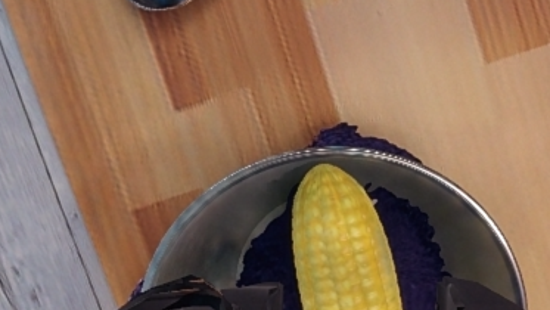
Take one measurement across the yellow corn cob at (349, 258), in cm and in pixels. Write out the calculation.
Actual size ≈ 3.1 cm
Opposite edges: (296, 268), (390, 252)
Apparent size = sqrt((390 - 296)^2 + (268 - 252)^2) = 95 px
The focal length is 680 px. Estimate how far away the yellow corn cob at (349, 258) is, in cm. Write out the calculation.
Distance = focal length * actual size / apparent size = 680 * 3.1 / 95 = 22.2 cm
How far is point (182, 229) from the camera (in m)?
0.19
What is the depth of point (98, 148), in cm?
25.9
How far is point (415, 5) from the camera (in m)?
0.25
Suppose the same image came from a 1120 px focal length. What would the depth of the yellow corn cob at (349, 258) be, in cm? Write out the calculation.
Distance = focal length * actual size / apparent size = 1120 * 3.1 / 95 = 36.5 cm
